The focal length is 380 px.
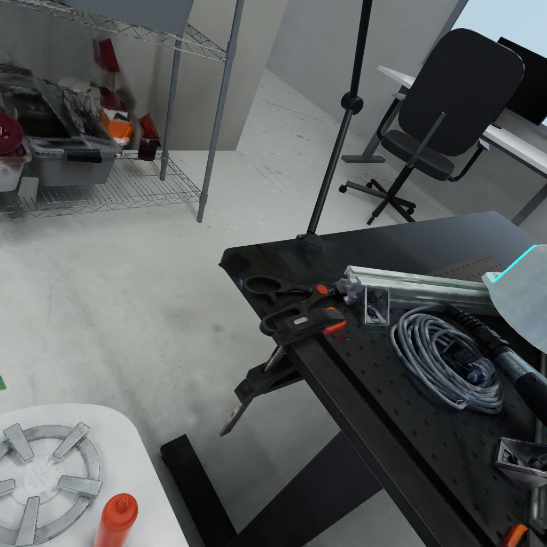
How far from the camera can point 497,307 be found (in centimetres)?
51.9

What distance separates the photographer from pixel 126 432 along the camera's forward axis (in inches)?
20.81

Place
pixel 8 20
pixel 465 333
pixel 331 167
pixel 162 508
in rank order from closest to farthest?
pixel 162 508
pixel 465 333
pixel 331 167
pixel 8 20

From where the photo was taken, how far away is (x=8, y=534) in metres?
0.398

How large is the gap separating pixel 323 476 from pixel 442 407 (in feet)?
0.713

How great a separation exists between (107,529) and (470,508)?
0.349m

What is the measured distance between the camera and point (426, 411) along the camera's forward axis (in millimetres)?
407

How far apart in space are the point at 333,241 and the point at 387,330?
0.194m

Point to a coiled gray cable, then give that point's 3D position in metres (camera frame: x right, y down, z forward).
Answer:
(473, 401), at (0.226, 0.145, 0.426)

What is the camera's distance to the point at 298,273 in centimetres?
52.1

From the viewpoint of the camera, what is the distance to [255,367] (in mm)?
434

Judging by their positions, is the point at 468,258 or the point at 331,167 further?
the point at 468,258

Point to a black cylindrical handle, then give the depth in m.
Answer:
(507, 361), 0.447 m

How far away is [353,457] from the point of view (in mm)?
488

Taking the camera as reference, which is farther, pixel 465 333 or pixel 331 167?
pixel 331 167

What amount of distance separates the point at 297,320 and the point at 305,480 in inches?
12.82

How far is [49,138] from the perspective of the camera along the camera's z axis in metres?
1.296

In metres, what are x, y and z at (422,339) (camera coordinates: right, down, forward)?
(0.185, 0.082, 0.470)

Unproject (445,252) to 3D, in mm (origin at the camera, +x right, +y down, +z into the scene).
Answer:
(351, -43, 768)

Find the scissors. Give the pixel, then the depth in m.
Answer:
[320,288], 0.495 m
